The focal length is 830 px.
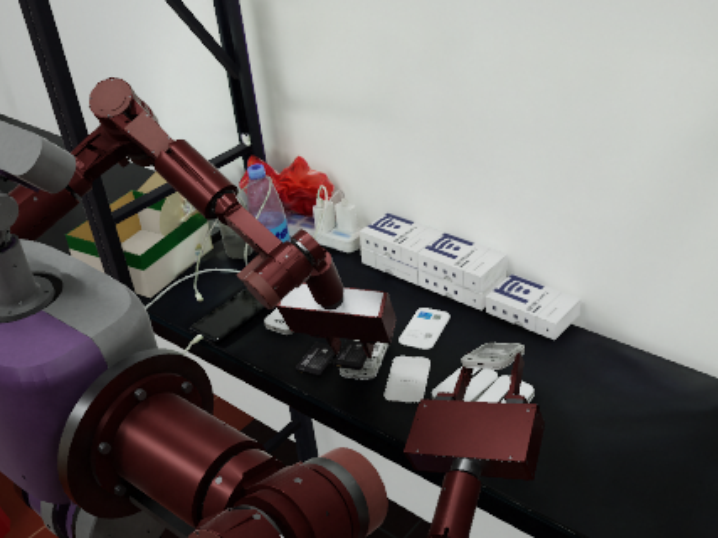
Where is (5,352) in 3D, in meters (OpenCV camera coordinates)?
(-0.333, 0.079, 0.791)

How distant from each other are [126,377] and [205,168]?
402mm

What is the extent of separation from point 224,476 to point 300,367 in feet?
2.16

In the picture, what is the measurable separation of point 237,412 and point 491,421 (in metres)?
1.61

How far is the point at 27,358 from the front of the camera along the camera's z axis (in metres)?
0.78

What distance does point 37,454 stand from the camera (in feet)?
2.72

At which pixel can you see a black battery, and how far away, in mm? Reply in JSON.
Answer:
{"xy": [350, 350], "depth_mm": 1350}

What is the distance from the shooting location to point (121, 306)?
0.83 metres

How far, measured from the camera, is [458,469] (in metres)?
1.01

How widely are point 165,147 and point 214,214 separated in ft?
0.38

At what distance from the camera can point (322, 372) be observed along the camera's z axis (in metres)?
1.36

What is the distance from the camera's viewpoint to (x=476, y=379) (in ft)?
4.27

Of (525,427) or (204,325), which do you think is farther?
(204,325)

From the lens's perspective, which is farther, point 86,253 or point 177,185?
point 86,253

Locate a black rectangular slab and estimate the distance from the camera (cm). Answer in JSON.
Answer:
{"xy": [221, 321], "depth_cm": 150.0}

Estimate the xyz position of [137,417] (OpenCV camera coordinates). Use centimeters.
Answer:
(-20.9, 14.0, 78.6)

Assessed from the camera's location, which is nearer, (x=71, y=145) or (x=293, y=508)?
(x=293, y=508)

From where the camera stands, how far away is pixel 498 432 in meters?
1.02

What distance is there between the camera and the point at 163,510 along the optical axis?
0.81 m
